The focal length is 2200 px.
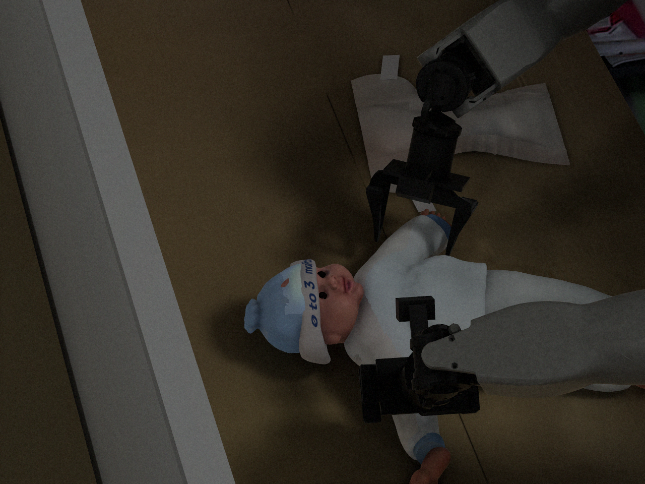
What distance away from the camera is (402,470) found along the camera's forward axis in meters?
2.595

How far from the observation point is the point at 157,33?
314.3 cm

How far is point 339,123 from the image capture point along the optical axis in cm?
302.5

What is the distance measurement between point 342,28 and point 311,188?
34.1 centimetres

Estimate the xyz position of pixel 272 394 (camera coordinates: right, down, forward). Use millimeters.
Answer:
(-61, 184, 2670)

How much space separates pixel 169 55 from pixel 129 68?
63 millimetres

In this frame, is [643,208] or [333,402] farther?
[643,208]

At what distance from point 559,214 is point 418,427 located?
0.476 metres

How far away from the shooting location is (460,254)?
2855 mm

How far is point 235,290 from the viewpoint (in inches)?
109.83

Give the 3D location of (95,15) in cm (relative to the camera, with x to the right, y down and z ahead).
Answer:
(-32.6, -32.6, 316.4)

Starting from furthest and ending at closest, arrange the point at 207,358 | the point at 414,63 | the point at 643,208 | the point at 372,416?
the point at 414,63 > the point at 643,208 > the point at 207,358 > the point at 372,416

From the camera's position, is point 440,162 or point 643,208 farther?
point 643,208

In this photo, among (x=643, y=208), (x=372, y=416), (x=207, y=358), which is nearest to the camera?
(x=372, y=416)

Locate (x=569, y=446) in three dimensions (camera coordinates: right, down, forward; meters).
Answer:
(0.296, 0.245, 2.633)

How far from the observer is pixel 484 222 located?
2.899 metres

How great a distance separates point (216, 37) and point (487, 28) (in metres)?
0.544

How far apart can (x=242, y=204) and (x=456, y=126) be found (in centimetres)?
32.4

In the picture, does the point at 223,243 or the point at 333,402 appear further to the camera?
the point at 223,243

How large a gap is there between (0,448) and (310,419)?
0.370 metres

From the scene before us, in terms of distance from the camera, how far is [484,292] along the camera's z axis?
8.825 ft

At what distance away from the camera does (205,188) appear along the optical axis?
9.578 feet

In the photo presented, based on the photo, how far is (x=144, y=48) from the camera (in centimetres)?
311.8
